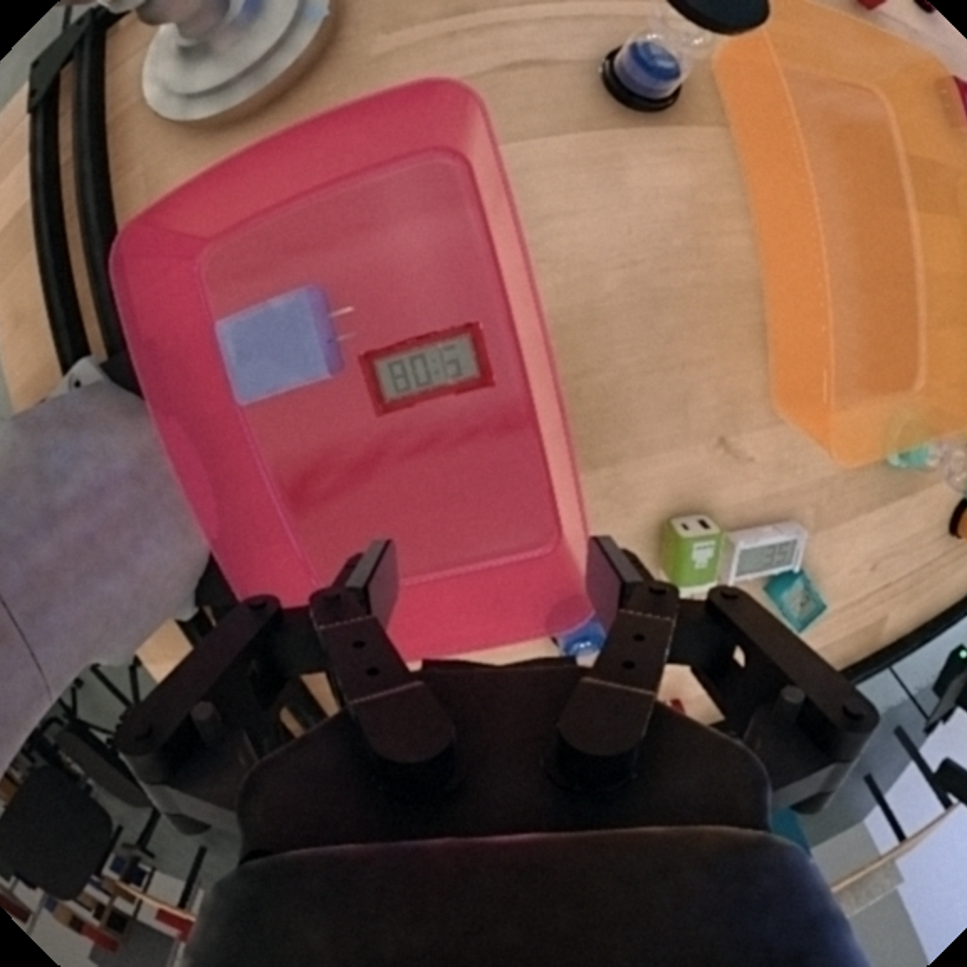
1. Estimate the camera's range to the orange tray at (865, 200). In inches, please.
7.1 in.
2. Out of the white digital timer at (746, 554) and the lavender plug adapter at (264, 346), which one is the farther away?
The white digital timer.
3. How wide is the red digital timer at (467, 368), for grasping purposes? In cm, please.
3.2 cm.
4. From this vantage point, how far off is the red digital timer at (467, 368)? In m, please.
0.214 m.
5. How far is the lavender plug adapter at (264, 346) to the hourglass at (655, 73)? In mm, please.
233 mm.
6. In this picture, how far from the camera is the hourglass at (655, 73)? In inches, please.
5.4 in.
